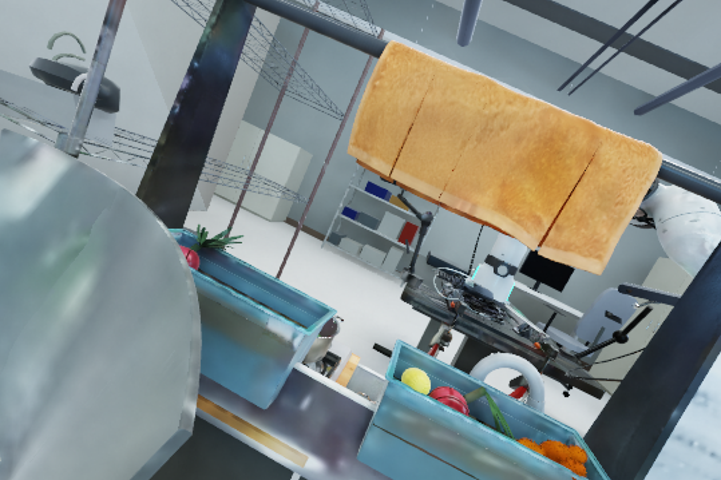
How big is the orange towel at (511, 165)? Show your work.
Physical size ~ 33.0 cm
Opposite edges: (361, 102), (633, 216)
Apparent size = sqrt((633 - 361)**2 + (216 - 102)**2) = 295 px
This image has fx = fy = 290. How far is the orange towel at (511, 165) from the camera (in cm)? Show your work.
Depth = focal length * physical size / apparent size = 290 * 33.0 / 295 = 32.4 cm
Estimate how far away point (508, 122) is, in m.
0.331
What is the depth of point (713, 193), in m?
0.318
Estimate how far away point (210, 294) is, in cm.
33.2
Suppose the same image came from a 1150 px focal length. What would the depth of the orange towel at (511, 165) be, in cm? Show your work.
Depth = focal length * physical size / apparent size = 1150 * 33.0 / 295 = 128.6 cm
